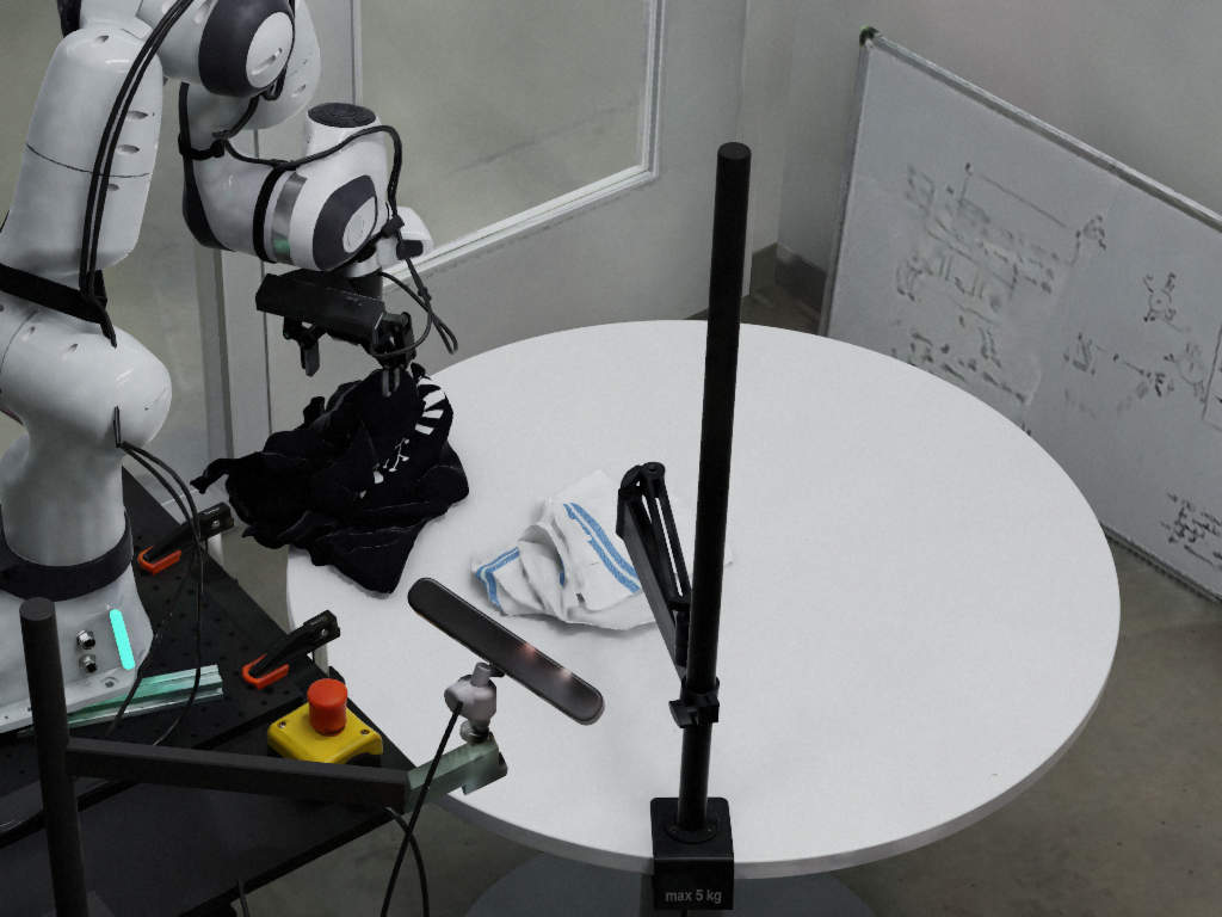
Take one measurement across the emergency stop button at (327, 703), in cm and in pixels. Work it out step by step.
Physical size ≈ 5.0 cm
Endpoints: (327, 678), (327, 732)
Apparent size = 732 − 678 = 54 px
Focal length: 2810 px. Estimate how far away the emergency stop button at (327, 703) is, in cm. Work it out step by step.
Distance from the camera = focal length × physical size ÷ apparent size = 2810 × 5.0 ÷ 54 = 260.2 cm
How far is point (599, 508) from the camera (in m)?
3.043
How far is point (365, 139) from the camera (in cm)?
280.6
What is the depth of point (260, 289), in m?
2.882
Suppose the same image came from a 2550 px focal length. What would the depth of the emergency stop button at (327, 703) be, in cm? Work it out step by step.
Distance from the camera = focal length × physical size ÷ apparent size = 2550 × 5.0 ÷ 54 = 236.1 cm
